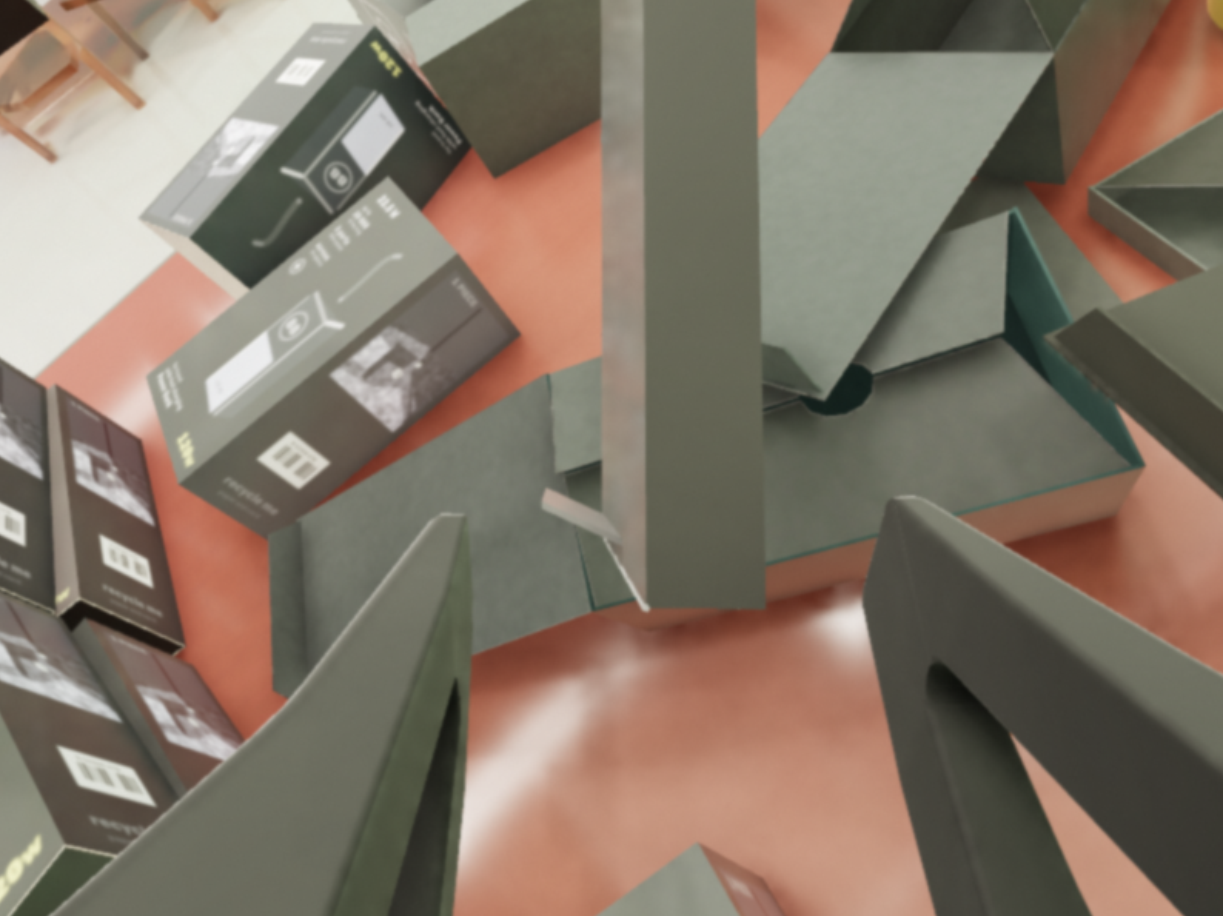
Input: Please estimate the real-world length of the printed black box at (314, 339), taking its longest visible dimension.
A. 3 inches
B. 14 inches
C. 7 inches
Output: C.
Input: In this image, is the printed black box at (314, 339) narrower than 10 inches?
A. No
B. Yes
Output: B.
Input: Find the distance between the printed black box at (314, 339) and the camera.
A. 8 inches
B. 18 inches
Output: B.
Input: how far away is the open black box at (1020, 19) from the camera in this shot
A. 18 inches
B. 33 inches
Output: A.
